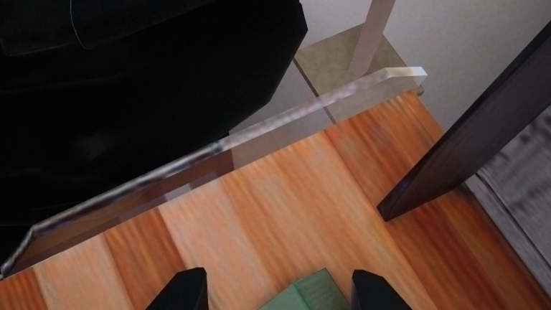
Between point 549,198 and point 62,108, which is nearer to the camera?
point 549,198

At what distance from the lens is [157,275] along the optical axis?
8.68 inches

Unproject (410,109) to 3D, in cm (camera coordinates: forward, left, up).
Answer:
(26.3, -7.2, 2.4)

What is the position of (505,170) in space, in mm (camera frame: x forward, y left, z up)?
(214, -101, -7)

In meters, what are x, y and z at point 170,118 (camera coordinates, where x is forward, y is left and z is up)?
(0.473, 0.102, 0.036)

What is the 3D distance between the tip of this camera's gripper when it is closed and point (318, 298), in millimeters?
31

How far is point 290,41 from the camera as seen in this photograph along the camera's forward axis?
540 millimetres

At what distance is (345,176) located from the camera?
0.803ft

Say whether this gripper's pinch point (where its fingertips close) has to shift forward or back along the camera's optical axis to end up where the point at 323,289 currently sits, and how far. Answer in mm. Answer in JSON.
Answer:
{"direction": "forward", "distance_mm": 31}

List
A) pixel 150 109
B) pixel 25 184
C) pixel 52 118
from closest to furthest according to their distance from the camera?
pixel 52 118 → pixel 25 184 → pixel 150 109

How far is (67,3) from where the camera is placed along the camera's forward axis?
0.282 metres

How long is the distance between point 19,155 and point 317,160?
0.236 m

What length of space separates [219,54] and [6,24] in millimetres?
202

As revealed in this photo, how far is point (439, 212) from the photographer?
23.9 centimetres

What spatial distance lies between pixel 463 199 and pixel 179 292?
0.496 feet

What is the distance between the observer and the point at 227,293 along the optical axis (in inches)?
8.62

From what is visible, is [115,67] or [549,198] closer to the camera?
[549,198]

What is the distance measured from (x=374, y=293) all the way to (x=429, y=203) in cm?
9.2

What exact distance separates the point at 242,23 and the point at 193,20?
0.209 feet

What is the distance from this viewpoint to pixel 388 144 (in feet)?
0.831

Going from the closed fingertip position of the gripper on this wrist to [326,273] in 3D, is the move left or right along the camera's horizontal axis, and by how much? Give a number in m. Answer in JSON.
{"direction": "right", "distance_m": 0.022}

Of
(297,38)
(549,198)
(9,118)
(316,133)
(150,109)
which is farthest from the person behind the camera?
(297,38)

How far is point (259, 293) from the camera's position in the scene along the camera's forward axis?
0.220 meters

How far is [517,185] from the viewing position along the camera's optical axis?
8.32 inches

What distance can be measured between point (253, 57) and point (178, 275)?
353 millimetres

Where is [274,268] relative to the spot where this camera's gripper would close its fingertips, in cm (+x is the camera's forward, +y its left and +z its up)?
(4.2, 0.2, 0.0)

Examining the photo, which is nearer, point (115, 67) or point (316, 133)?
point (316, 133)
